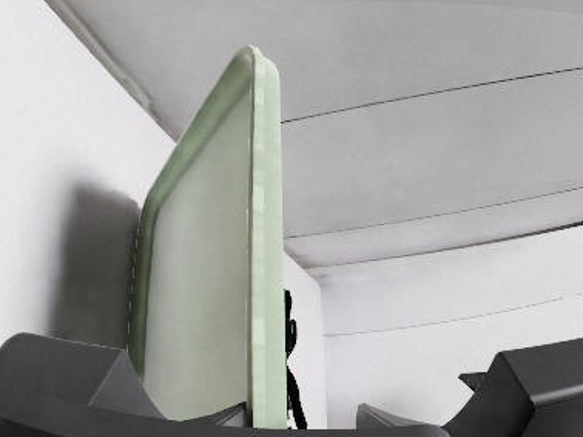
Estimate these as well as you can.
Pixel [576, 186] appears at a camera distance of 725mm.
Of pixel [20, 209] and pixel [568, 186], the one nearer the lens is pixel [20, 209].
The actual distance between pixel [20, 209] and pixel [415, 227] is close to 792mm.
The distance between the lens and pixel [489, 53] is 394mm.
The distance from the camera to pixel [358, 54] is 398mm.
